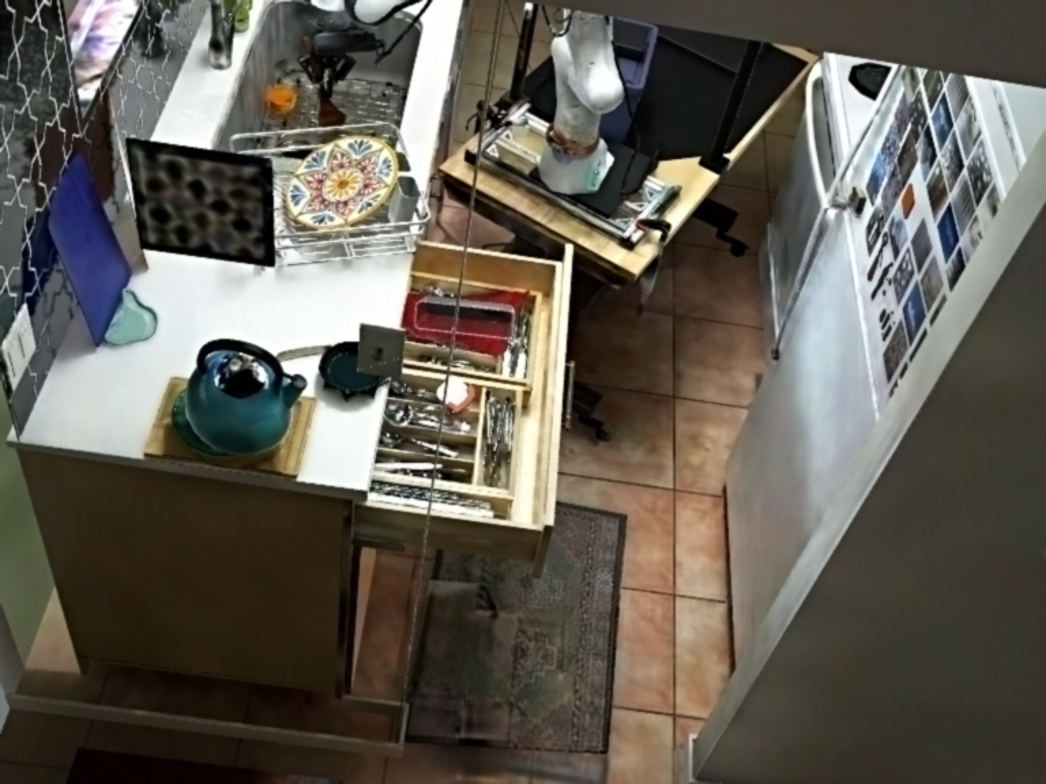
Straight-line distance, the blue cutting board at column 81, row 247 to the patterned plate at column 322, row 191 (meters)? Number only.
0.57

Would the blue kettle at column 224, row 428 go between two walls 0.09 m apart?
no

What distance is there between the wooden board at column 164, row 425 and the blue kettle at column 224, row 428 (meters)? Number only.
0.19

